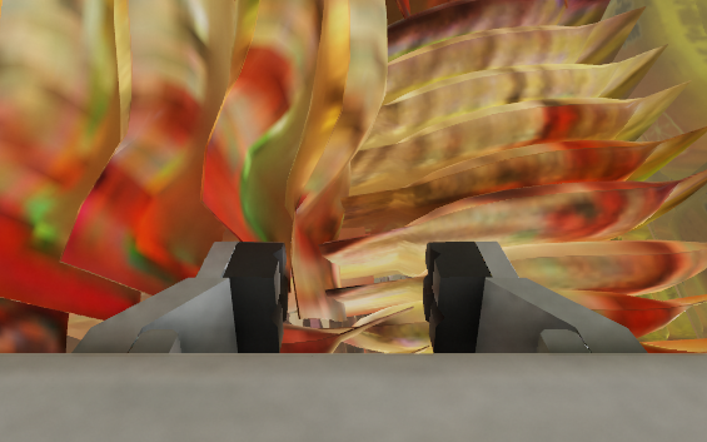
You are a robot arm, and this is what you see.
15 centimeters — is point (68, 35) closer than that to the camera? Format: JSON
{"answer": true}
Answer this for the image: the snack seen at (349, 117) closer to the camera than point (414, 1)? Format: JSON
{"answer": true}
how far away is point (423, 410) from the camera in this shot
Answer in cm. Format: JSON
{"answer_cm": 5.1}
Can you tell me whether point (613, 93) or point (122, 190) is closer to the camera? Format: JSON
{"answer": "point (122, 190)"}
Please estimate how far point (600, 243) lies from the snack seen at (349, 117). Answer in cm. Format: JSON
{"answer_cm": 8.4}
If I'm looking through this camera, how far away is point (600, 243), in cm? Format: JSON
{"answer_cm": 13.9}
